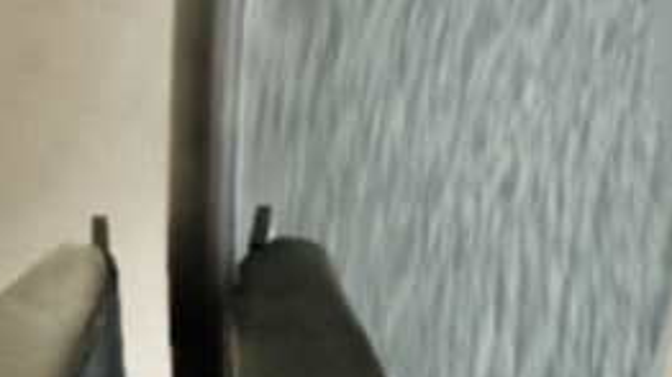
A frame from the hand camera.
Depth estimate for point (206, 268), please. Reply in plain English.
Answer:
In camera coordinates, point (206, 268) has a depth of 9.6 centimeters.
i need the depth for point (37, 247)
Reply in plain English.
Answer:
The camera is separated from point (37, 247) by 23.8 centimeters.
Quick check: how far is point (314, 214) from point (291, 1)? Reply in plain English.
Answer:
Point (291, 1) lies at a distance from point (314, 214) of about 2.2 centimeters.
Find the distance between point (314, 214) and the camera. Reply in plain English.
Answer:
Point (314, 214) sits 14.9 centimeters from the camera.
In three-dimensional space, how far apart are point (262, 352) and point (37, 247)? Reply in plain English.
Answer:
In the real scene, point (262, 352) and point (37, 247) are separated by 15.4 centimeters, point to point.
Estimate the distance from the camera to point (24, 170). Reply in plain English.
Answer:
The depth of point (24, 170) is 23.1 centimeters.
Give me the range from the camera to point (262, 352). Reply in plain English.
Answer:
Point (262, 352) lies at roughly 8.8 centimeters from the camera.
How far would I have to move to get from point (24, 170) to point (160, 119) in a straight line? Reply in plain English.
Answer:
Straight-line distance, point (24, 170) to point (160, 119): 3.3 centimeters.
